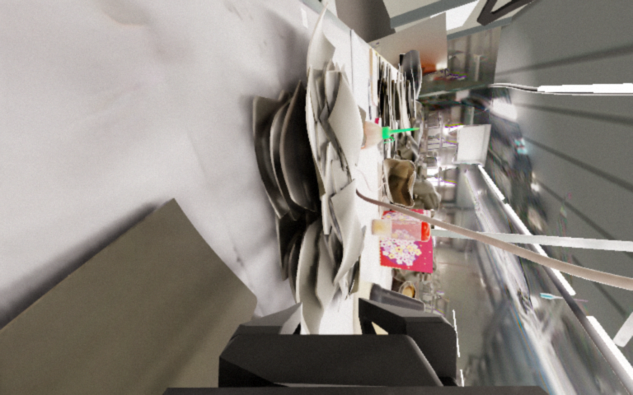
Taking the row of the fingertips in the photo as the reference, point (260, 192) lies above it.
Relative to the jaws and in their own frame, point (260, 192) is 7.0 cm left, 8.7 cm up and 6.5 cm forward.
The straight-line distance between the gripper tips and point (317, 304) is 11.2 cm.
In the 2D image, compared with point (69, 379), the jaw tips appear higher.
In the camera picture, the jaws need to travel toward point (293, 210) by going up.
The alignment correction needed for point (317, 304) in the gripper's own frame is 0.9 cm left and 5.1 cm down.
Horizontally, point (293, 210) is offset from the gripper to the left.
